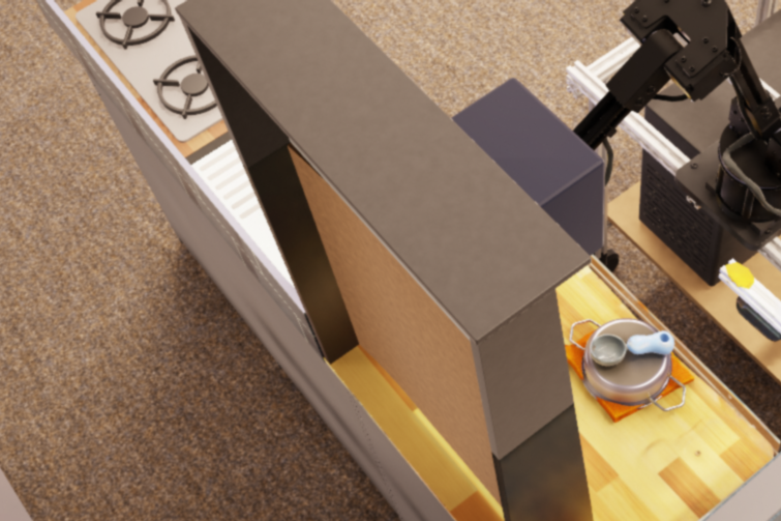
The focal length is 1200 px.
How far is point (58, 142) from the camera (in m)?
2.141
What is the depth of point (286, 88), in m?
0.787
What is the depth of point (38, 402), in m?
1.880
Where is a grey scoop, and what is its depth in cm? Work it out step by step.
Pixel: (612, 348)
Edge pixels: (589, 351), (674, 346)
Size in the image = sqrt((674 - 589)**2 + (351 - 346)**2) = 85 px
Actual size ~ 8.5 cm
Distance from the camera = focal length * actual size / size in the image = 1200 * 8.5 / 85 = 120.0 cm
